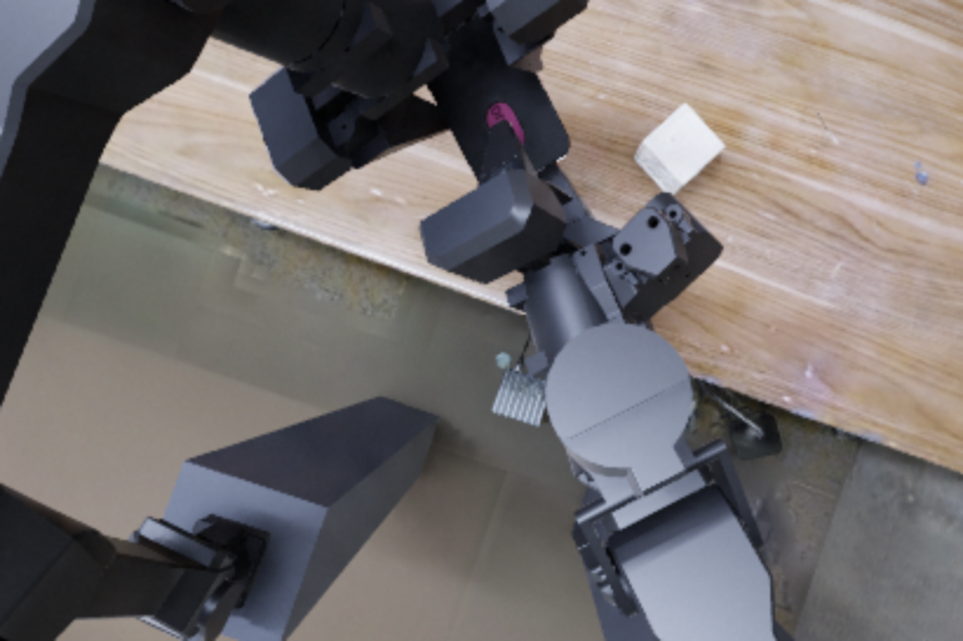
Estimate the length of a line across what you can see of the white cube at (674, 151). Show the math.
Physical size ≈ 7.0 cm
Endpoints: (649, 175), (705, 124)
Apparent size = √((705 - 649)² + (175 - 124)²) = 76 px
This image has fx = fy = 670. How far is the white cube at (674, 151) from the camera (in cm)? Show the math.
Depth = focal length · physical size / apparent size = 670 · 7.0 / 76 = 61.7 cm
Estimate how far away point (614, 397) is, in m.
0.261
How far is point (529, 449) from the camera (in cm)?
150.3
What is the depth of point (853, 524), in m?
1.446
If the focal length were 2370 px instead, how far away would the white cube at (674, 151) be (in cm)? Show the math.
Depth = focal length · physical size / apparent size = 2370 · 7.0 / 76 = 218.3 cm
